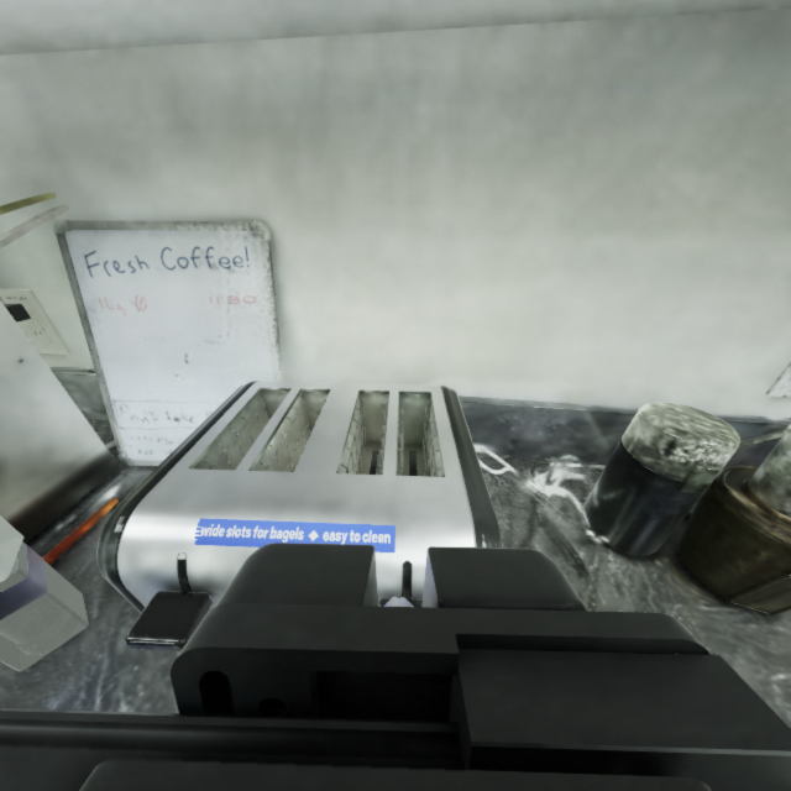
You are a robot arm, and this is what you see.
The gap from the gripper tips to the square salt mill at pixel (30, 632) is around 14.3 inches.
The gap from the gripper tips to the black coffee grinder at pixel (684, 441) is around 12.4 inches.
The gap from the gripper tips to the spot at pixel (754, 637) is around 16.2 inches.
The gap from the gripper tips to the spot at pixel (587, 564) is around 12.9 inches.
The gap from the gripper tips to the spot at pixel (775, 628) is around 17.2 inches.
